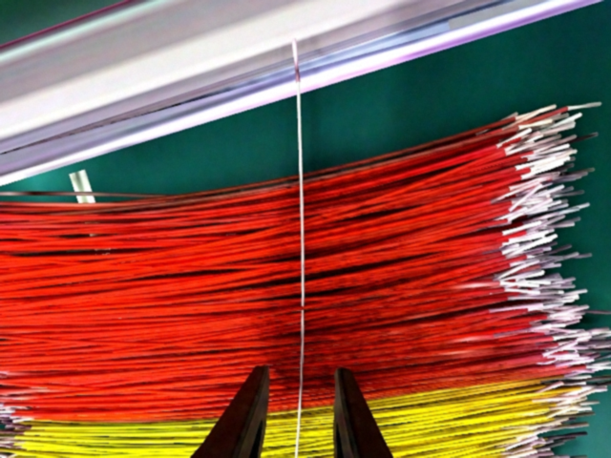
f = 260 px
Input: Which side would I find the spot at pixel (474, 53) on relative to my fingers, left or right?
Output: right
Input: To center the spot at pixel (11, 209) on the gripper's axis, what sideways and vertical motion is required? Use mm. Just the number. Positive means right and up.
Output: (-114, +52)
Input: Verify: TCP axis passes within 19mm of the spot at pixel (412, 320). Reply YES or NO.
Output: NO
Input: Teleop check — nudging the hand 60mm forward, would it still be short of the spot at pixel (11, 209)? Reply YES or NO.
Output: NO
